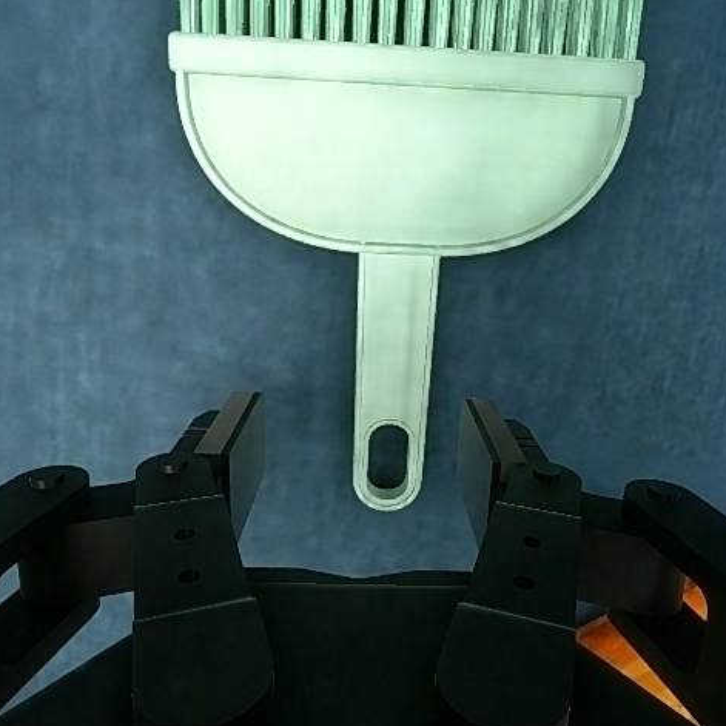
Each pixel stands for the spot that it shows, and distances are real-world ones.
Straight-line distance, the spot at (347, 339) to the spot at (665, 125): 10.6 cm.
In camera coordinates, the spot at (398, 514) has a depth of 20.4 cm.
The spot at (87, 221) is at a depth of 17.9 cm.
The photo places the spot at (178, 608) at a depth of 7.0 cm.
The range from the camera to the spot at (347, 339) is 18.8 cm.
The spot at (387, 666) appears at a camera distance of 7.1 cm.
In this image, the depth of the spot at (449, 332) is roughly 18.7 cm.
